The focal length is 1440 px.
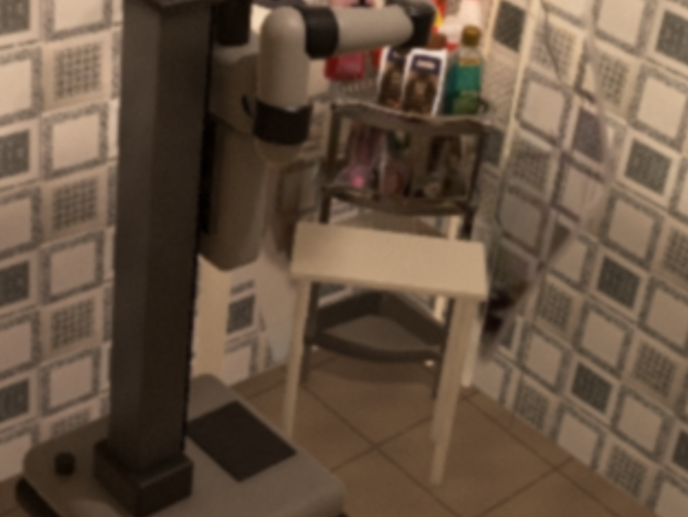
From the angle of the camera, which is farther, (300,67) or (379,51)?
(379,51)

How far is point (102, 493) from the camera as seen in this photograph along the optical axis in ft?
9.086

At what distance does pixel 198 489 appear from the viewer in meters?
2.806

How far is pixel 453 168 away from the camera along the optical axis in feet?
10.380

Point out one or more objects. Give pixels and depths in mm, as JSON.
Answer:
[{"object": "green bottle", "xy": [462, 78], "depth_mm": 3020}, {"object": "small stool", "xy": [445, 269], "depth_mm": 2946}, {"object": "white bottle", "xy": [427, 75], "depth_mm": 3004}, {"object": "grey corner shelf rack", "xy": [427, 205], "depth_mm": 3150}]

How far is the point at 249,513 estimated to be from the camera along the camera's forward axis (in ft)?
9.071

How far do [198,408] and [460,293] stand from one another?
596 millimetres

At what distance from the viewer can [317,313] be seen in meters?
3.452

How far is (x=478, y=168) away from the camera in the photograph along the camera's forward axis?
309.3cm

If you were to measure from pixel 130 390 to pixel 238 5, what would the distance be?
738 millimetres

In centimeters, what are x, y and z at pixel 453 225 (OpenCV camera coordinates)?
(25.5, -7.6, 333.5)

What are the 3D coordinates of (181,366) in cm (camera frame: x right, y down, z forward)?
(-29.3, 19.4, 262.6)

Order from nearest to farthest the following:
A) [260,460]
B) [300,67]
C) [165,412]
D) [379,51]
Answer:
[300,67] → [165,412] → [260,460] → [379,51]

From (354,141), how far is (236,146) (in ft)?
2.632

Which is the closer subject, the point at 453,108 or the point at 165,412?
the point at 165,412

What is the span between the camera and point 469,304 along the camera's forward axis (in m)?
2.922

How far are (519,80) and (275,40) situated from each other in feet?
3.130

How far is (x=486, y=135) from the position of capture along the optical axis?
304.9cm
